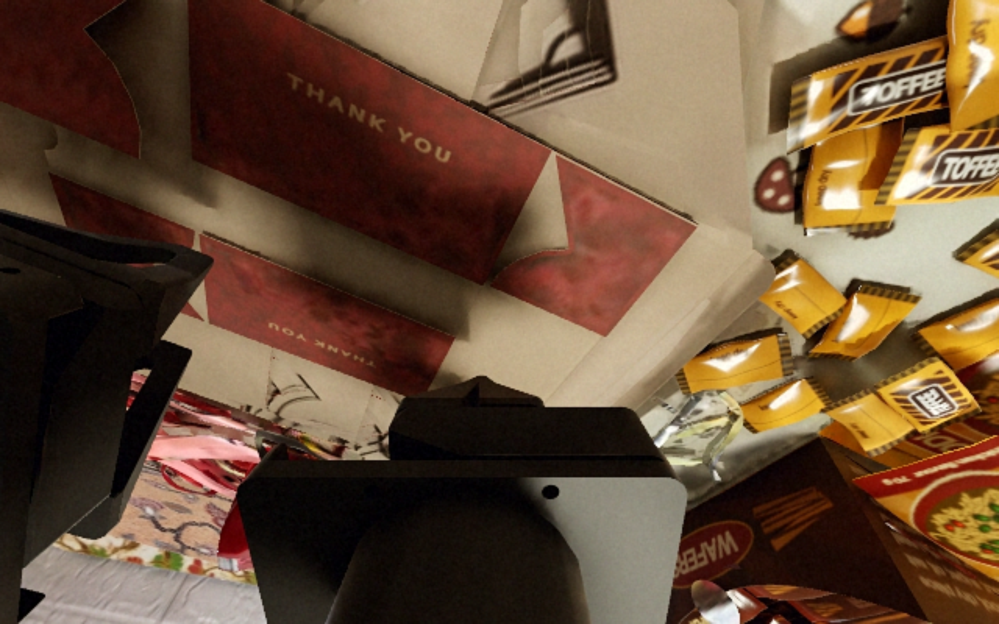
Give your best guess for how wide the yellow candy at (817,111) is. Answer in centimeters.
Maybe 2.3 centimetres.

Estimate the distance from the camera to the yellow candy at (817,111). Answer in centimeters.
It's roughly 13.7 centimetres from the lens.

